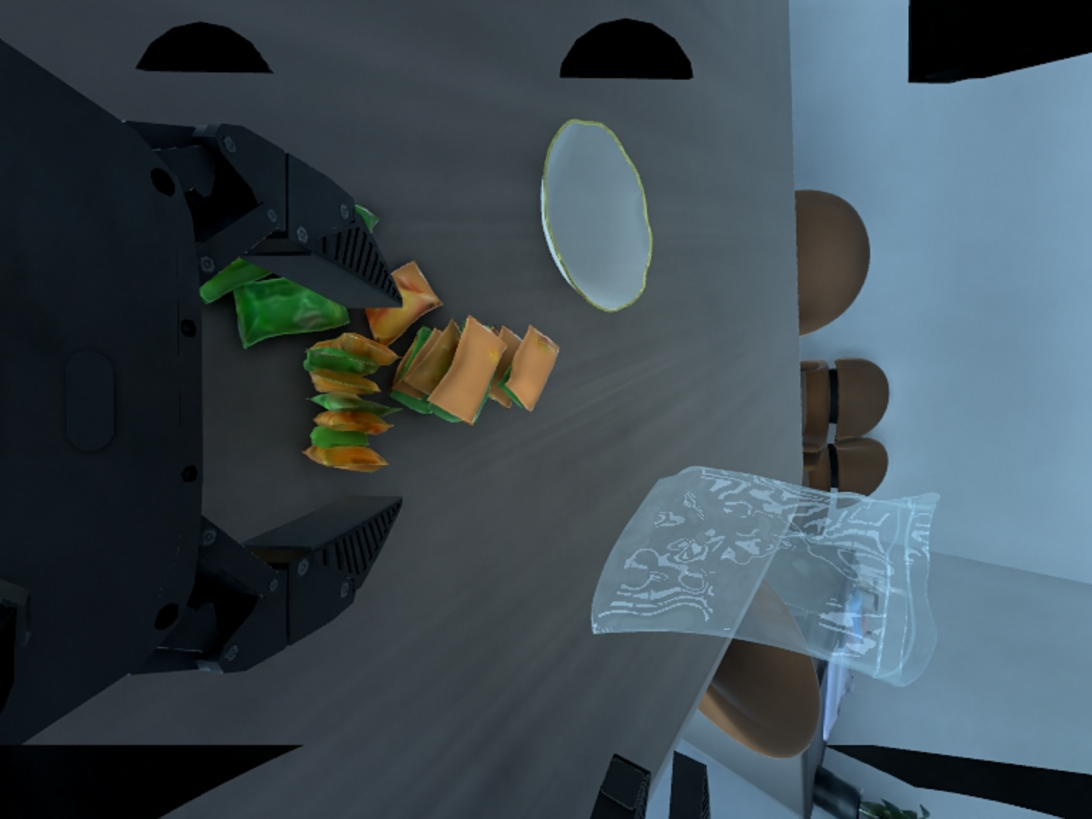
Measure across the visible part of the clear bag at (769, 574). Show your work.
Physical size ≈ 14.1 cm
Edge pixels: (762, 643), (780, 480)
Size in the image = √((780 − 762)² + (643 − 480)²) = 164 px
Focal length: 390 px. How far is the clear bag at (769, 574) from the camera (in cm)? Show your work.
Distance from the camera = focal length × physical size / size in the image = 390 × 14.1 / 164 = 33.5 cm
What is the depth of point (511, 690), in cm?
31.9
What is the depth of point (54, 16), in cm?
14.4
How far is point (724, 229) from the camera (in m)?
0.61
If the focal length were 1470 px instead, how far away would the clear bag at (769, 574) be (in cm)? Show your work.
Distance from the camera = focal length × physical size / size in the image = 1470 × 14.1 / 164 = 126.4 cm
